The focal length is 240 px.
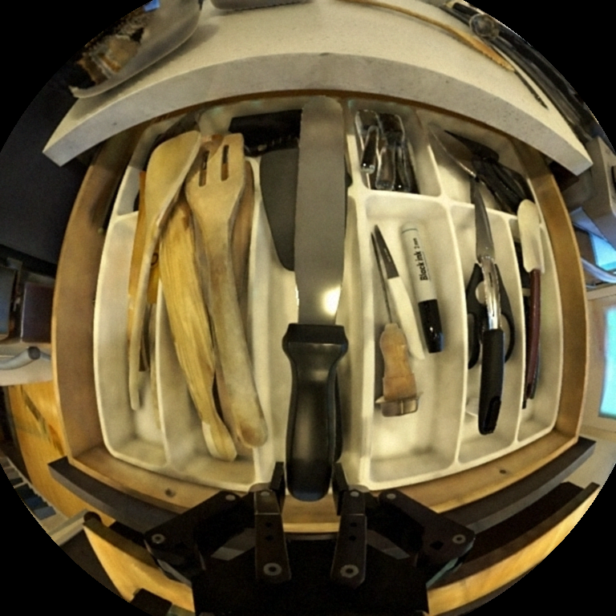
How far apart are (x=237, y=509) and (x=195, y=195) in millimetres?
229

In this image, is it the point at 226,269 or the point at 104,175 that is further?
the point at 104,175

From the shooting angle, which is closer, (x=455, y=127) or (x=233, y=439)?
(x=233, y=439)

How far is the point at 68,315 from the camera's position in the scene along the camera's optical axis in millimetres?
167

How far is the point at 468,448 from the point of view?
19.1 centimetres

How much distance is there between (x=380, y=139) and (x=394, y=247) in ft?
0.478

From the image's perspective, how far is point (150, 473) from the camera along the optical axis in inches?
6.46

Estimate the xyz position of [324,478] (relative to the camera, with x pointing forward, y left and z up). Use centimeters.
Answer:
(12.6, -1.1, -11.0)

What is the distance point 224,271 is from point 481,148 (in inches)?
15.68

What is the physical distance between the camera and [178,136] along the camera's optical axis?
0.523 feet

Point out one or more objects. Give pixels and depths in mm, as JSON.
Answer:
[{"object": "flat wooden utensil", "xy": [218, 441], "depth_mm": 201}, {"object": "wooden spoon", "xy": [157, 200], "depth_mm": 170}, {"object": "slotted wooden spatula", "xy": [245, 403], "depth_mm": 165}, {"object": "black handled knife", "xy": [320, 295], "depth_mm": 129}]

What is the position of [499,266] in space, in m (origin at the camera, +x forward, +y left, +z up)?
(0.217, -0.228, 0.049)

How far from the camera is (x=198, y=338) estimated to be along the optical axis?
0.194 m

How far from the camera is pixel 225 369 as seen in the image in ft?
0.546

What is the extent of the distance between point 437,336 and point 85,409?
0.400 m

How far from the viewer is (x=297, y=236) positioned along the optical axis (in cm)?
12.8

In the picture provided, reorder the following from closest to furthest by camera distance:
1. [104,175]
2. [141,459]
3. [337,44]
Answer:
[337,44]
[141,459]
[104,175]

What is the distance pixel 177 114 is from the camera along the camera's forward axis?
266 millimetres
